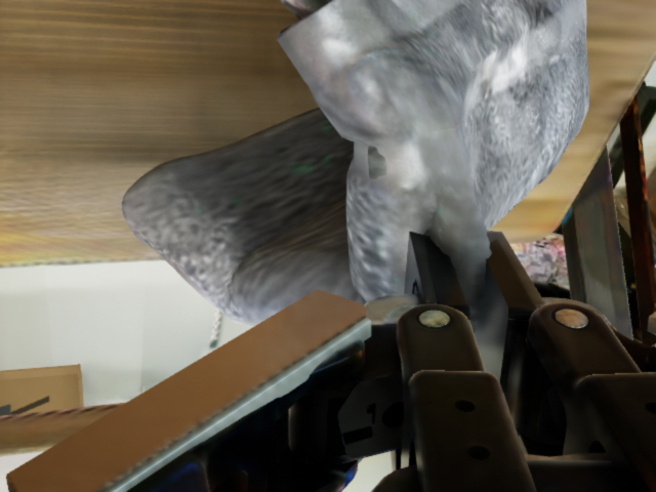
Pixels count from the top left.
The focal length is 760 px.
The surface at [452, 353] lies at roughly 4.5 inches from the camera.
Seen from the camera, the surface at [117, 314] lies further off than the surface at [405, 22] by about 52.9 inches.
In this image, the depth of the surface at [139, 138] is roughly 13.1 inches.
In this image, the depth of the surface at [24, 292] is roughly 55.4 inches.
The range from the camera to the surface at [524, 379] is 5.0 inches.
